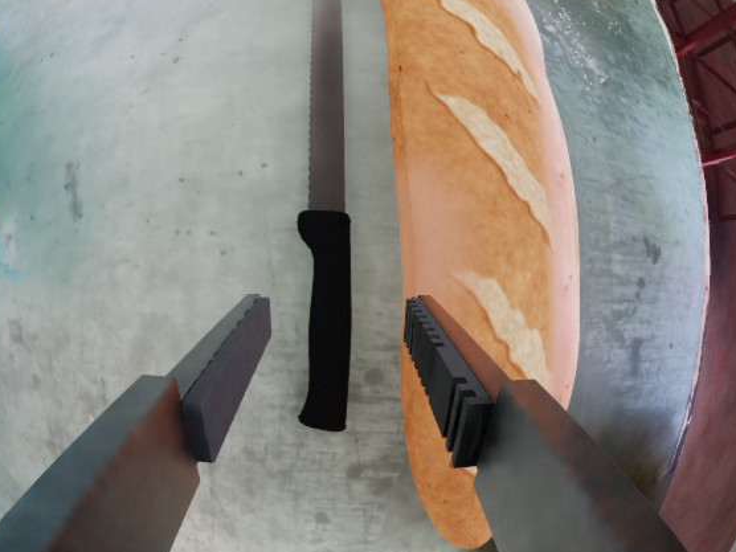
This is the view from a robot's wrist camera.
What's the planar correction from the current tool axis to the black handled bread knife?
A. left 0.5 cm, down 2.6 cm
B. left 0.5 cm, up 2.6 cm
B. left 0.5 cm, up 2.6 cm
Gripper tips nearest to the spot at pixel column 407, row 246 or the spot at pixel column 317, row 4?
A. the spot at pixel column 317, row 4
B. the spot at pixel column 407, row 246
B. the spot at pixel column 407, row 246
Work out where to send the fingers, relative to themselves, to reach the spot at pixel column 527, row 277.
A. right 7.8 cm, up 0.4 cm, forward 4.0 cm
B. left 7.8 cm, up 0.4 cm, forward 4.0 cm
A. right 7.8 cm, up 0.4 cm, forward 4.0 cm
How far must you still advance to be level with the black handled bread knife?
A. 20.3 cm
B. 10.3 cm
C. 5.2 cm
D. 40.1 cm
B. 10.3 cm
